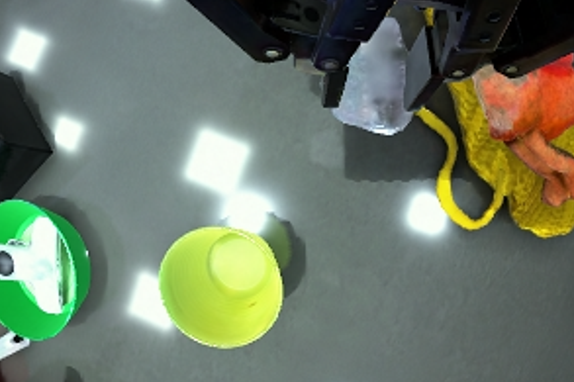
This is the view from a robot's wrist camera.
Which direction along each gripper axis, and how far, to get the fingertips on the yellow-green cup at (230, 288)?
Left 8.5 cm / down 9.8 cm / forward 16.8 cm
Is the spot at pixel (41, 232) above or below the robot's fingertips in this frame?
Below
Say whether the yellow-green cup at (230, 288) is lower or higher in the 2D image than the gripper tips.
Lower
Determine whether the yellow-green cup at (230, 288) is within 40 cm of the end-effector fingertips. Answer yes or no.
Yes
